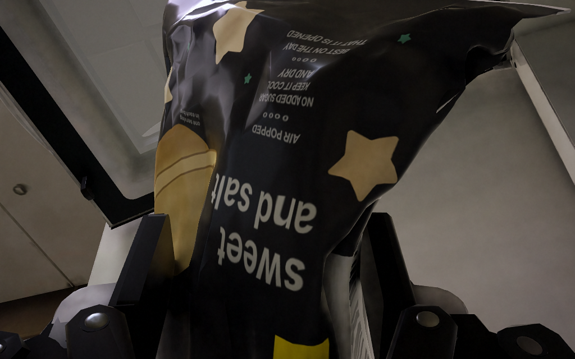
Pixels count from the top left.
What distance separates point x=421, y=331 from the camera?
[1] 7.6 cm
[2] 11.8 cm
[2]

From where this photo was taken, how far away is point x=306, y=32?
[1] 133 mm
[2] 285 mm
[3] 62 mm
[1]

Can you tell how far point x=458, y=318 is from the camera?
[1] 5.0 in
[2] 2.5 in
[1]

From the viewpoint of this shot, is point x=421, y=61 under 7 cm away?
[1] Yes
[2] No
[2]

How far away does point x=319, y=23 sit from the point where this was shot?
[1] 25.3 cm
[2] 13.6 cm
[2]

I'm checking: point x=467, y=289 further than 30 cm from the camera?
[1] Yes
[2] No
[1]

